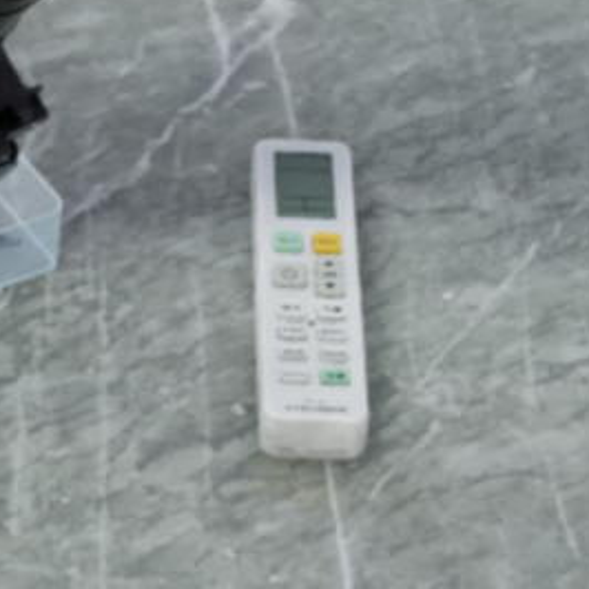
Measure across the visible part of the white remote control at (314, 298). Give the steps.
Real size: about 3.7 cm
Edges: (255, 300), (360, 297)
Size in the image = sqrt((360 - 255)^2 + (300 - 297)^2) = 105 px
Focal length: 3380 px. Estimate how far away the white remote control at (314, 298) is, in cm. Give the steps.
Depth = focal length * real size / size in the image = 3380 * 3.7 / 105 = 119.1 cm
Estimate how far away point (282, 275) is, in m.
1.181
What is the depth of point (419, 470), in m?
1.139
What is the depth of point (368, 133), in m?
1.280
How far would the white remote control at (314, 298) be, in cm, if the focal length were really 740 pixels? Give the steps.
Depth = focal length * real size / size in the image = 740 * 3.7 / 105 = 26.1 cm
